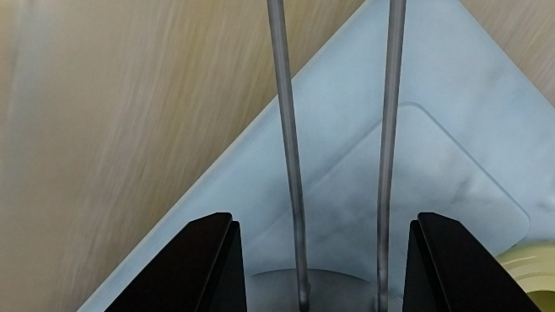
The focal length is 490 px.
Input: Identify the one nearer the gripper fingertips: the metal pot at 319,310 or the surface at 67,130. Format: JSON
Output: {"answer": "metal pot"}
Input: Along the approach axis, how far is the surface at 55,171 ahead of the jaws? In cm, please. Format: JSON
Output: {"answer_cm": 12.6}
Input: What distance lies between the surface at 202,171 and the tips of the gripper? In cm, please. Format: JSON
Output: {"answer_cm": 14.2}
Input: For alignment with the surface at 55,171, what lateral step should the arm take? In cm, please. Format: JSON Use signs: + is right.
Output: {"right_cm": -12.3}
